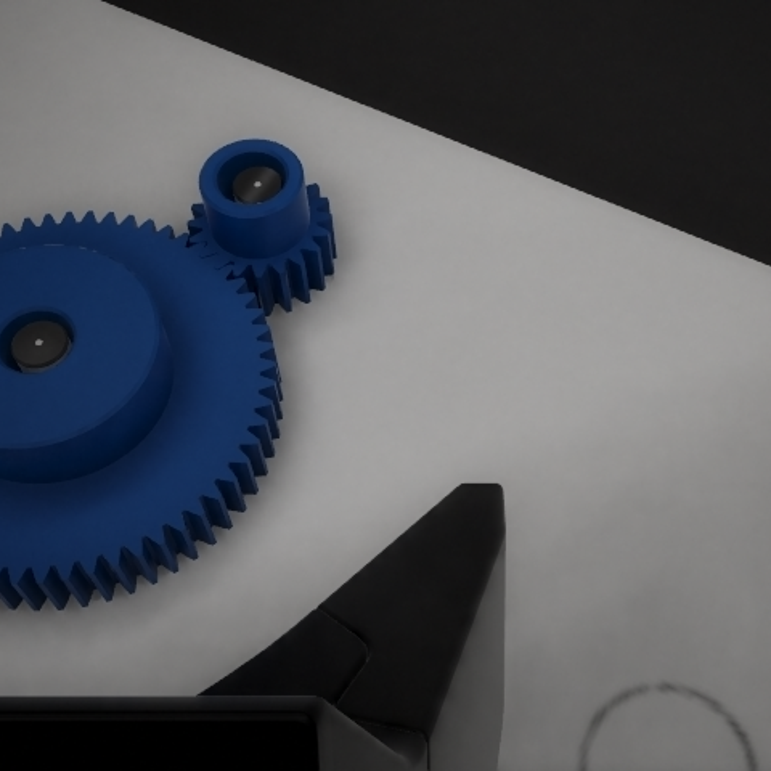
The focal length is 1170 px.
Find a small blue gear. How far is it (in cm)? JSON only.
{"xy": [272, 241], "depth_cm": 17.8}
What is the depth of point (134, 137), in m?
0.207
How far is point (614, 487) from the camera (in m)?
0.173
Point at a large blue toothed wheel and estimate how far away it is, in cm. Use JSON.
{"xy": [190, 405], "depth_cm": 16.7}
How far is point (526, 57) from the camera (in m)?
0.232
